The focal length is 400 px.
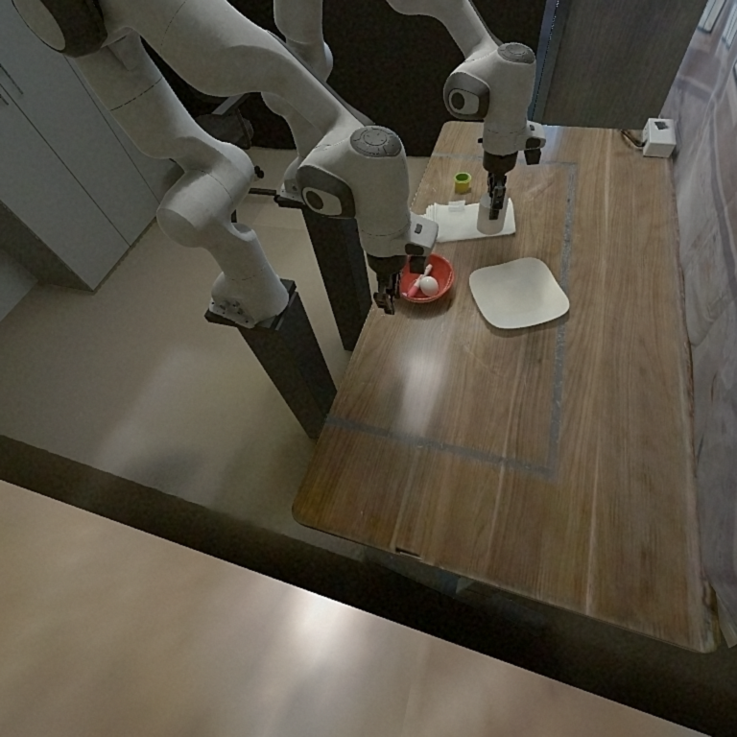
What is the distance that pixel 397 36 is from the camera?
2280 mm

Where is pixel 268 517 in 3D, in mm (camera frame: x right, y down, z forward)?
(-420, 625, 1678)

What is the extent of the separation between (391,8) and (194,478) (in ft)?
8.67

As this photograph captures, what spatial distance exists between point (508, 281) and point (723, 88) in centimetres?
67.4

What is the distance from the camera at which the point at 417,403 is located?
910 millimetres

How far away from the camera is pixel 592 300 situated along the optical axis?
999 mm

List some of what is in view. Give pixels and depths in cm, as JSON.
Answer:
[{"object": "white dish", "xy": [508, 300], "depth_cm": 102.6}, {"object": "white paper roll", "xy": [484, 225], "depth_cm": 104.5}, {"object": "white power strip box", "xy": [655, 134], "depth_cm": 123.6}]

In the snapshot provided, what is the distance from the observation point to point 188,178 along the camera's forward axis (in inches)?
30.16

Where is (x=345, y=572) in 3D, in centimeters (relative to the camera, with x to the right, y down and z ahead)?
(-8.6, 78.1, 153.4)

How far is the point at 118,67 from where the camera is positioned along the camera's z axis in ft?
2.02

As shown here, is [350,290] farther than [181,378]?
No

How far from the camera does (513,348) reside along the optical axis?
3.131ft

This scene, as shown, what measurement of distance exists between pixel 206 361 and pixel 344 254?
1097 mm

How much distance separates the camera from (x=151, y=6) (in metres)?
0.48

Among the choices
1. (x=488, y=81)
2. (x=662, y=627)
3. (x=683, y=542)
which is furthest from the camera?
(x=488, y=81)

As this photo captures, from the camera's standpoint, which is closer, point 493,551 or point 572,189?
point 493,551

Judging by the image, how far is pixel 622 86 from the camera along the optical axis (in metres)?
2.21

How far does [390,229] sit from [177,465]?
5.478 feet
